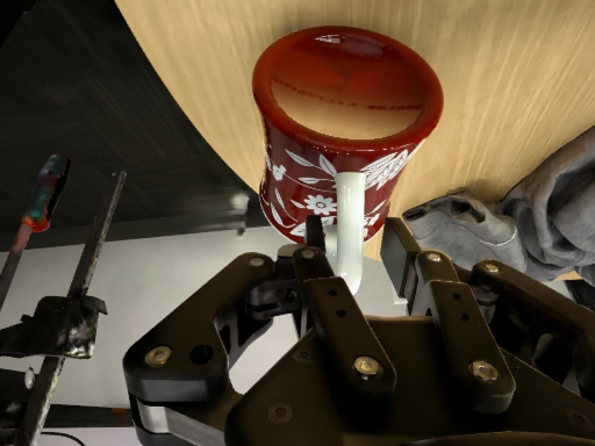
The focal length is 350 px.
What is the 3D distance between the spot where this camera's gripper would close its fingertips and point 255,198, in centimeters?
151.6

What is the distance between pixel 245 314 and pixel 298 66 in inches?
4.75

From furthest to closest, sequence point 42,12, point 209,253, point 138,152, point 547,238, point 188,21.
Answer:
point 209,253
point 138,152
point 42,12
point 547,238
point 188,21

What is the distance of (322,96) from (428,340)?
0.381 ft

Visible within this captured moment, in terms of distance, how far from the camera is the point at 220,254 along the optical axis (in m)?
1.643

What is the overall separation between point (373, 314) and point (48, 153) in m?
1.428

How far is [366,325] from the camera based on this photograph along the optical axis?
86 mm

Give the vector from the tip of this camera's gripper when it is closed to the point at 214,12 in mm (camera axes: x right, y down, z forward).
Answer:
(-70, -117, 11)

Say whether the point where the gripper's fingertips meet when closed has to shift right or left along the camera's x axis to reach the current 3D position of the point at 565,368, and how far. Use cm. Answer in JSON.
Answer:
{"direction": "right", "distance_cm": 5.6}

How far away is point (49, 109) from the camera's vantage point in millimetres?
1186

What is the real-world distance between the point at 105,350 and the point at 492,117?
1.698 meters

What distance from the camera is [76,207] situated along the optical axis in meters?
1.709

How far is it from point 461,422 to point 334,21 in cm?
19.2

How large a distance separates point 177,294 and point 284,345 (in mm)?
548

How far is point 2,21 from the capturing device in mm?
328

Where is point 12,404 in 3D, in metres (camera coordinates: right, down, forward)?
(-0.183, 0.117, 0.225)

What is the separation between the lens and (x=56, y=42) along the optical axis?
980 mm

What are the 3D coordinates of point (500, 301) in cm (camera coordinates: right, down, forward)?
(7.4, 2.9, 12.9)

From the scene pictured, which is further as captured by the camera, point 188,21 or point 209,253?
point 209,253

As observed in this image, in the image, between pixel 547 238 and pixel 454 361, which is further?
pixel 547 238

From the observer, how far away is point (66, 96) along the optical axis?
114.2cm

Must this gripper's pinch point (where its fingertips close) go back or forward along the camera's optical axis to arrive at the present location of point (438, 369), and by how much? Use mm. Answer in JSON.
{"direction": "back", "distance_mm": 91}

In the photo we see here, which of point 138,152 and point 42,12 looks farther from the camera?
point 138,152

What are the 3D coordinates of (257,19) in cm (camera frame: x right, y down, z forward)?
(-2.2, -11.0, 18.9)

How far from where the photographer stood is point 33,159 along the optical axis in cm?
140.3

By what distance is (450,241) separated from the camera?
38.8 cm

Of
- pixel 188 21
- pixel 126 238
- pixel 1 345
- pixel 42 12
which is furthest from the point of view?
pixel 126 238
